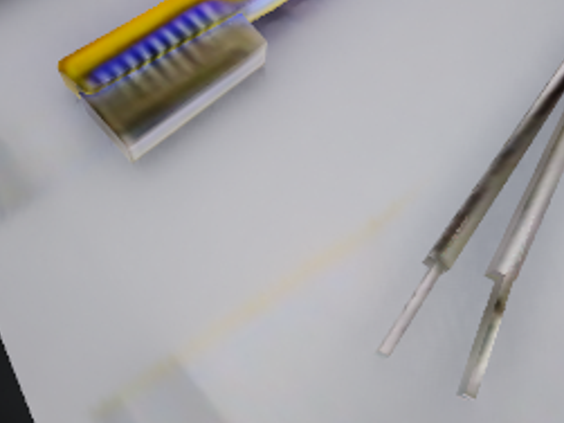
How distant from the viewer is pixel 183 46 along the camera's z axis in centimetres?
13.7

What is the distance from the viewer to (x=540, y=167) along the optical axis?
0.466 feet

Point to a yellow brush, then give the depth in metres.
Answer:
[133, 97], 0.133 metres

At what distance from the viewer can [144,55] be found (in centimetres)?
13.4

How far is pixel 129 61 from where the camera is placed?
0.13 metres

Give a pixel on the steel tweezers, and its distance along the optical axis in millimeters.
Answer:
(490, 181), 139 millimeters
